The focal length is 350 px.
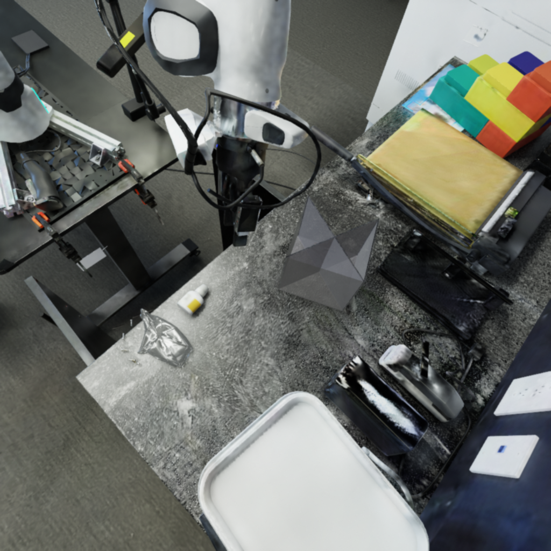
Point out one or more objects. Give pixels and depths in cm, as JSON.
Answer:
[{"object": "black power cable", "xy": [473, 351], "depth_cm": 74.0}, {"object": "white bottle", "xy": [188, 302], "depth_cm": 73.4}, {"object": "black electric pencil sharpener", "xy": [366, 404], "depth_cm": 60.1}]

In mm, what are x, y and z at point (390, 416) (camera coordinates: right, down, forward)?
(194, 237, 594)

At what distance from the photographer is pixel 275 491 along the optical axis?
1.358 ft

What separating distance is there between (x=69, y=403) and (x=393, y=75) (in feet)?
6.790

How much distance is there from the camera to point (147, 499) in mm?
1323

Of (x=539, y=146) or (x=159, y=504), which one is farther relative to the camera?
(x=159, y=504)

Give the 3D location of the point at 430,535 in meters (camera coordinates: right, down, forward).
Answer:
(0.244, 0.410, 0.558)

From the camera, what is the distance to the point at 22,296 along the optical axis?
64.11 inches

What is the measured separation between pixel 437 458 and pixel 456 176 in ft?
2.158

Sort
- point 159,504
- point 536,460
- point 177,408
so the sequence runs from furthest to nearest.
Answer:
point 159,504 → point 177,408 → point 536,460

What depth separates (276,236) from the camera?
847 mm

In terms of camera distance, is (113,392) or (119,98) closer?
(113,392)

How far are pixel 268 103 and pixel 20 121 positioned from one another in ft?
2.784

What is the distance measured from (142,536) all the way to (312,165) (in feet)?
6.268

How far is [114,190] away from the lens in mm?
993

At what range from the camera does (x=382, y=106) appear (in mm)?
1864

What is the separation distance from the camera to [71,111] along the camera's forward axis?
1095mm

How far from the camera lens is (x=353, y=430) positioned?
0.675m
